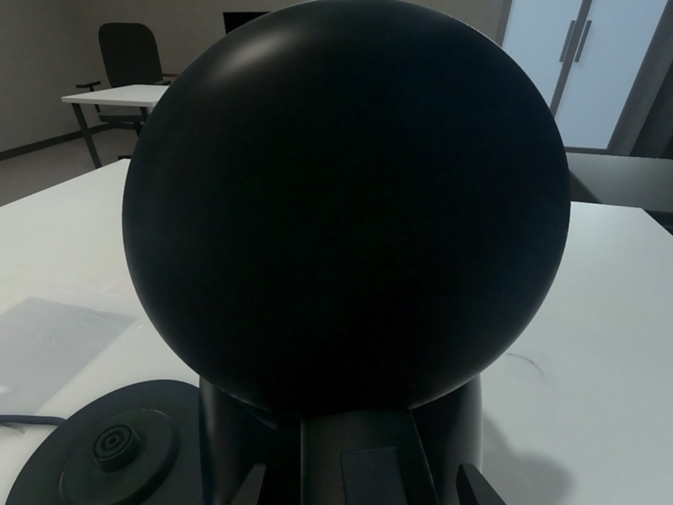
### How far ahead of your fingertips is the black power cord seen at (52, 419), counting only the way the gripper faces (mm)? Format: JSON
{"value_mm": 153}

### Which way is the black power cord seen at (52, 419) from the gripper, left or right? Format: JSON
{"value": "left"}

